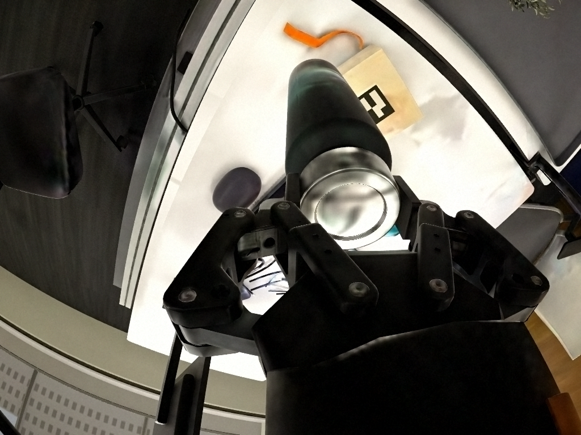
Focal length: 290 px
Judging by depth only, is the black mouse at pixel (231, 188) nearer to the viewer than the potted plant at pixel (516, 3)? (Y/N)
N
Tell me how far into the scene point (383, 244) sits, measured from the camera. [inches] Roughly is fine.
27 inches
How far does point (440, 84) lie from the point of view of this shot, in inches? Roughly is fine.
16 inches
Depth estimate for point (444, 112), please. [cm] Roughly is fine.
45 centimetres
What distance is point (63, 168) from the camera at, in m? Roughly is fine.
0.78 metres
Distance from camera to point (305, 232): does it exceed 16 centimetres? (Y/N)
N
